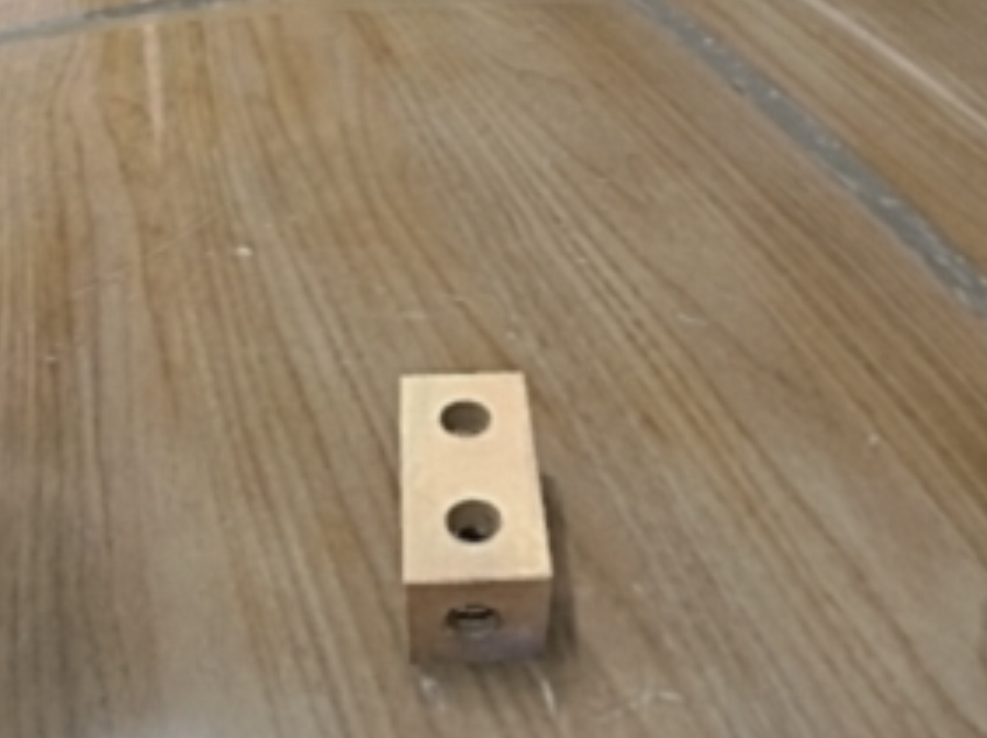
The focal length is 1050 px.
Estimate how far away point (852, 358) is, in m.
0.301
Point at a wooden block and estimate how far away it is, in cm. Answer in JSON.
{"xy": [463, 571], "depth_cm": 20.5}
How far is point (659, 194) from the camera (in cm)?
36.2
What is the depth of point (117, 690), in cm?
21.6
